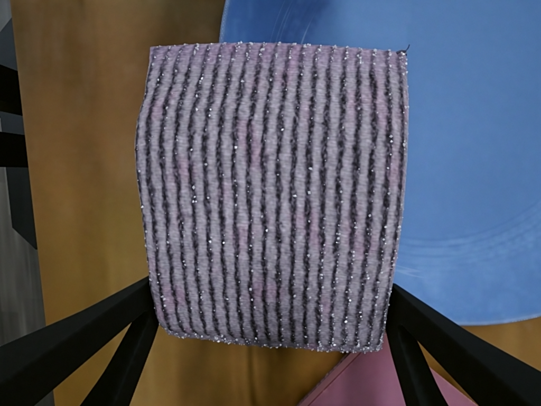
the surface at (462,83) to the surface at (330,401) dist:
218 mm
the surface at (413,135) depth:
155 mm
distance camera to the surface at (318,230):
84 mm
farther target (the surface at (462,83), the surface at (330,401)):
the surface at (330,401)
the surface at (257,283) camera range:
87 mm
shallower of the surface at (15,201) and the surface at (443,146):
the surface at (443,146)
